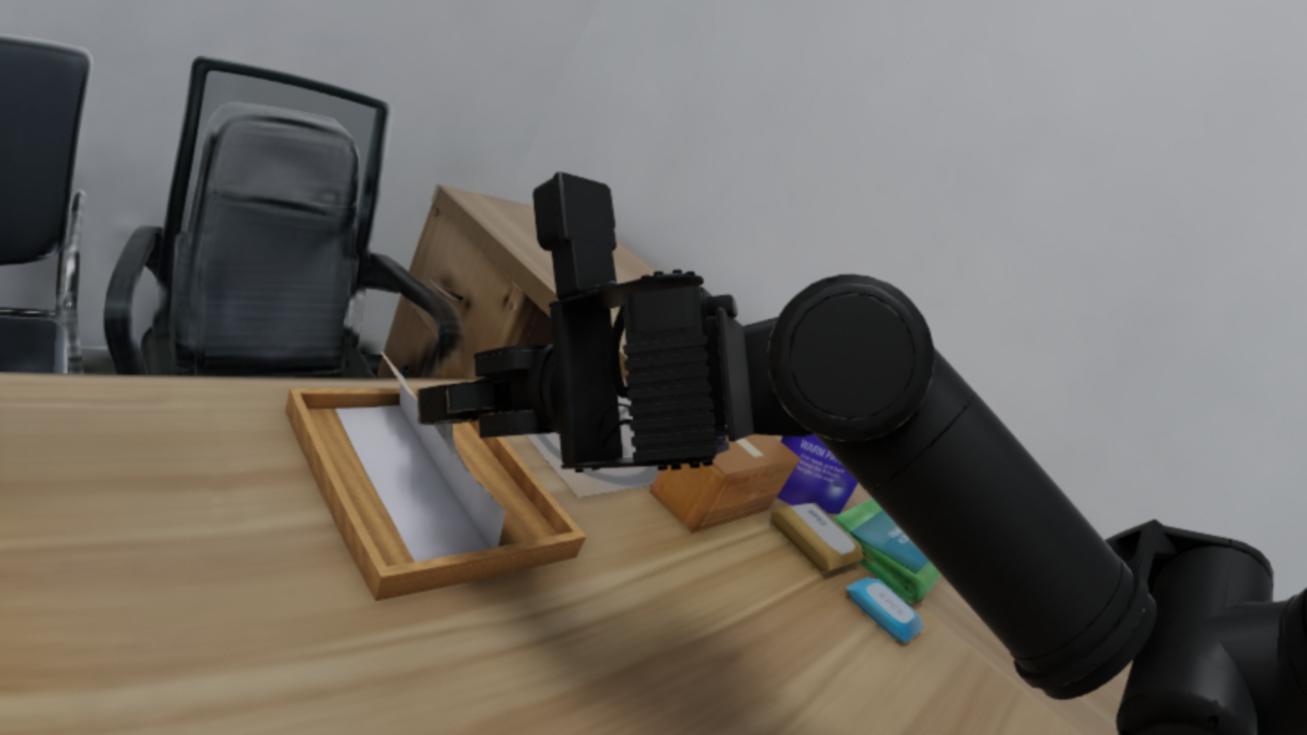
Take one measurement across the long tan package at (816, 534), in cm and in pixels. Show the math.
Physical size ≈ 9.5 cm
Opposite edges: (788, 506), (847, 565)
Apparent size = √((847 - 788)² + (565 - 506)²) = 83 px
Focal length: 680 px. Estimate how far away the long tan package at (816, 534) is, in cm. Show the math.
Depth = focal length × physical size / apparent size = 680 × 9.5 / 83 = 77.8 cm
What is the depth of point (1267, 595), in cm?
26.4
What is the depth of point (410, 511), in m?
0.480
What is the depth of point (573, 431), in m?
0.368
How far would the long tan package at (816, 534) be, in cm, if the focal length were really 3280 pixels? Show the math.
Depth = focal length × physical size / apparent size = 3280 × 9.5 / 83 = 375.4 cm
